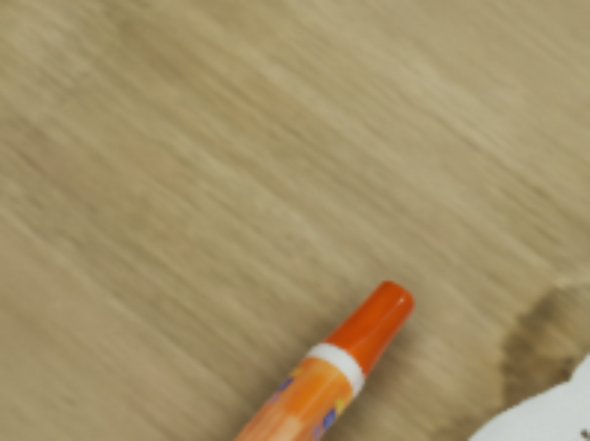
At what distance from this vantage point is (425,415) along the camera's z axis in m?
1.190

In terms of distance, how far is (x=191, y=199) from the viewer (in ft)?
4.034

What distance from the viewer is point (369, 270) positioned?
1.218 meters

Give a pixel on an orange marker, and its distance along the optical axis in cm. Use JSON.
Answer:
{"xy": [300, 404], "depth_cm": 117.0}

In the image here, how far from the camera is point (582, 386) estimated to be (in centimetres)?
117.9

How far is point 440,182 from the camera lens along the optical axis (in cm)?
123.8

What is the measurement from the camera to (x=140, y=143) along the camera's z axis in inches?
48.84

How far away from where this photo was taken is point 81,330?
3.940ft

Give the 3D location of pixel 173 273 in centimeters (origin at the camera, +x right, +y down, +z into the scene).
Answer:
(-3.1, 1.4, 121.4)

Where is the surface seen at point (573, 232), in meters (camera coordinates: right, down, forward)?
(0.072, 0.003, 1.230)

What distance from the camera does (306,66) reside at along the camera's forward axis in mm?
1260
